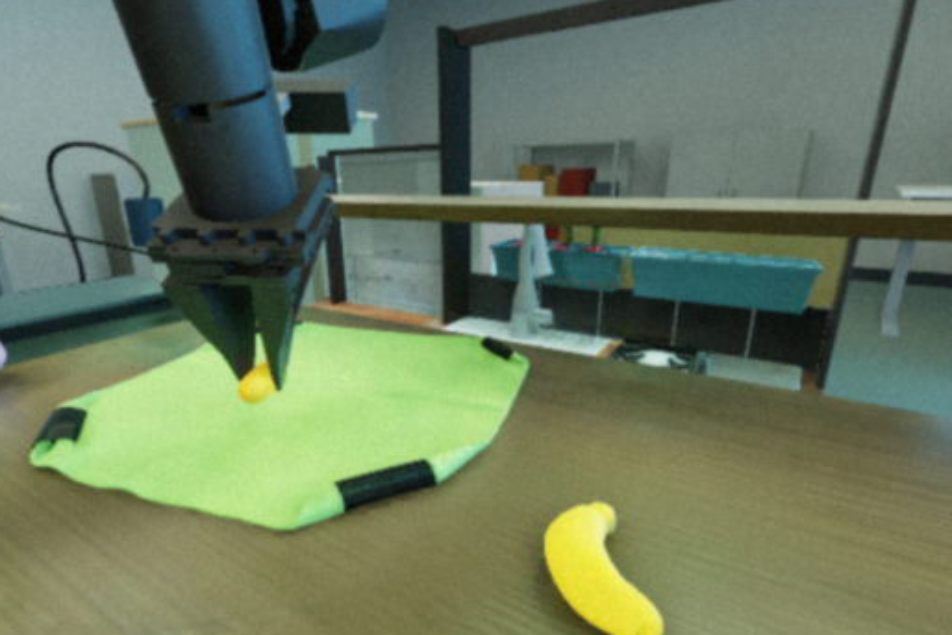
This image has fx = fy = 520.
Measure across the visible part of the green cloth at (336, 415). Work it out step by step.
Real size ≈ 29.5 cm
Edge pixels: (70, 478), (525, 371)
Size in pixels = √((525 − 70)² + (478 − 371)²) = 467 px
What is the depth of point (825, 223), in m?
0.288
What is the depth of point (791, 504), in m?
0.243
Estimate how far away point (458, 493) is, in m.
0.257
